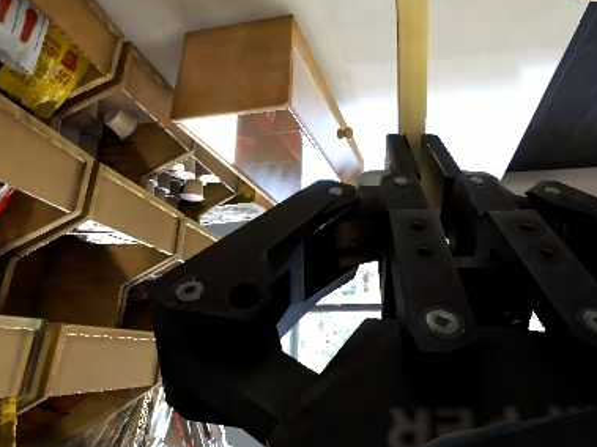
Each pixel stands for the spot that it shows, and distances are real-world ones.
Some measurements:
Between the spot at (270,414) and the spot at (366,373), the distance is 1.6 cm.
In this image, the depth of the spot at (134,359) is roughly 47.8 cm.
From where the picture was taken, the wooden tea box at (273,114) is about 38.3 cm away.
